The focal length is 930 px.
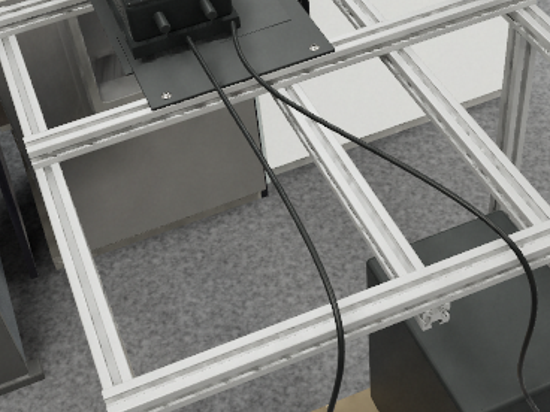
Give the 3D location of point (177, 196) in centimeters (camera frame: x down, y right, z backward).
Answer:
(-1.5, -14.9, -140.9)

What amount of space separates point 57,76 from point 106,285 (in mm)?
364

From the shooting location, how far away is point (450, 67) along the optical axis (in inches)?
59.28

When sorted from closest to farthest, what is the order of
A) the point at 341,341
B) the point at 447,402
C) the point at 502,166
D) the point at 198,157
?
the point at 341,341 → the point at 502,166 → the point at 447,402 → the point at 198,157

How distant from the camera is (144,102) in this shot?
75.3cm

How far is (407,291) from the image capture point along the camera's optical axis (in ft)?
1.965

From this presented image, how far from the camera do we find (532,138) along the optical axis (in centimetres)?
154.1

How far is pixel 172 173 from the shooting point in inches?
54.12

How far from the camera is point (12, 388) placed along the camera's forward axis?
128.7cm

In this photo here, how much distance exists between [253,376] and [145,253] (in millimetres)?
881

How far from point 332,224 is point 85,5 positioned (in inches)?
26.28

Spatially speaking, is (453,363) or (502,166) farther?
(453,363)

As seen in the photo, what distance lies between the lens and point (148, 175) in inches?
53.48

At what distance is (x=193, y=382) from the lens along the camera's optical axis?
22.29 inches

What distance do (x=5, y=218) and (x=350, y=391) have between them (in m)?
0.654

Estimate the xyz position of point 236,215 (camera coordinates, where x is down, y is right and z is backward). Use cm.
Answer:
(1.5, -6.1, -148.2)

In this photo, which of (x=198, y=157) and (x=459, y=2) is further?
(x=198, y=157)

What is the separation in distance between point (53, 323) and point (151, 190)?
9.60 inches

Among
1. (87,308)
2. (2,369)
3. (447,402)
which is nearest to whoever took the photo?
(87,308)

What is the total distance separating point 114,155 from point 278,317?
1.081 ft

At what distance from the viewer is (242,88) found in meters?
0.772

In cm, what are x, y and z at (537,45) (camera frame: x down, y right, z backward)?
(-14.0, 22.9, -81.1)

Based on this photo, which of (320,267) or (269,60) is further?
(269,60)
